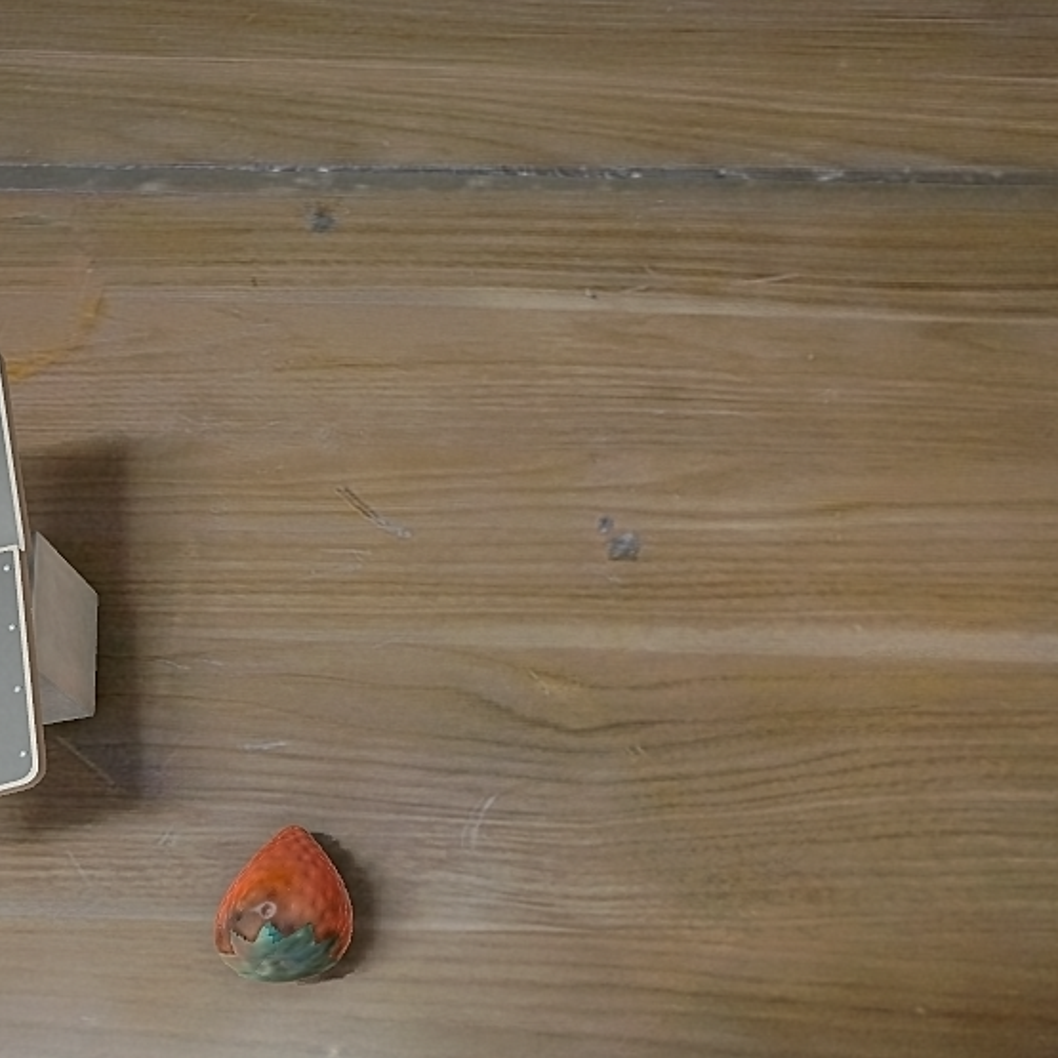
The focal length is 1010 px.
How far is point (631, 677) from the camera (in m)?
0.394
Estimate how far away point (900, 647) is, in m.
0.401
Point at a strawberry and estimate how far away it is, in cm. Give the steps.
Position in the image: (252, 933)
Edges: (240, 872), (333, 965)
Apparent size = √((333 - 240)² + (965 - 872)²) = 132 px
True size ≈ 4.2 cm
Distance = focal length × true size / apparent size = 1010 × 4.2 / 132 = 32.1 cm
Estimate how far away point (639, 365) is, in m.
0.466
